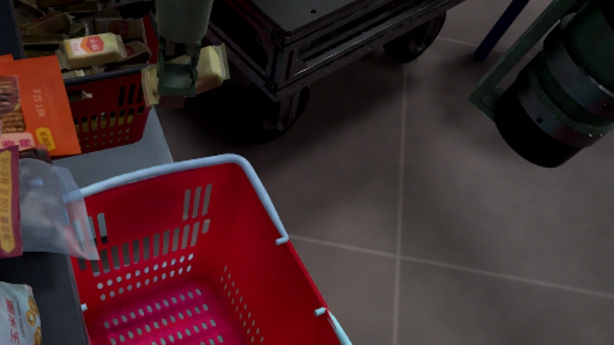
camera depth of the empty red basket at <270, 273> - 0.795 metres.
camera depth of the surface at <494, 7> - 1.611 metres.
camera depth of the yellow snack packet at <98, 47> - 0.898 metres.
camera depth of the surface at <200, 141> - 1.218 metres.
